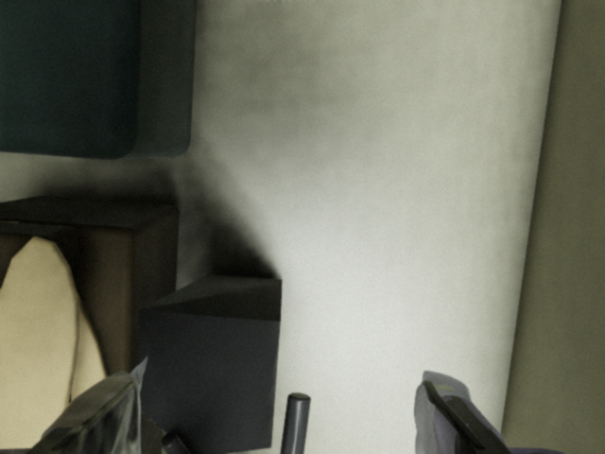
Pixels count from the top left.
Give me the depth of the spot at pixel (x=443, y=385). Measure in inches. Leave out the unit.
4.2

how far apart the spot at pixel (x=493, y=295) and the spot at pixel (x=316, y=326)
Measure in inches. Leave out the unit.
4.3

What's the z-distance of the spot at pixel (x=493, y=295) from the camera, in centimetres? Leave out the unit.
31.4

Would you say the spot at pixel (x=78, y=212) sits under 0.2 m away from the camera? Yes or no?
no

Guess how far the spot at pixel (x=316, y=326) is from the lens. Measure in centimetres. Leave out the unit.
31.3

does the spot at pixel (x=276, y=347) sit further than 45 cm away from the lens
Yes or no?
no

